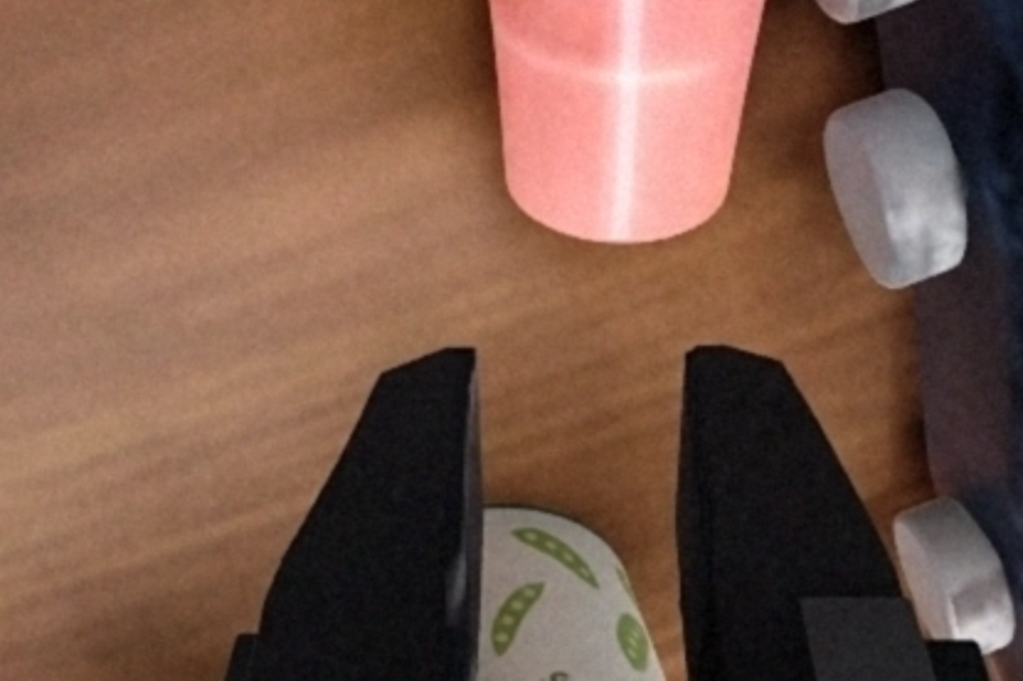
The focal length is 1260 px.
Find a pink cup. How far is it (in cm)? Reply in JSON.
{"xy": [582, 28], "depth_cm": 15.3}
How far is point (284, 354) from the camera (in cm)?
20.8
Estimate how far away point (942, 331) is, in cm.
21.9
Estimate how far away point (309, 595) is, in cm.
10.2
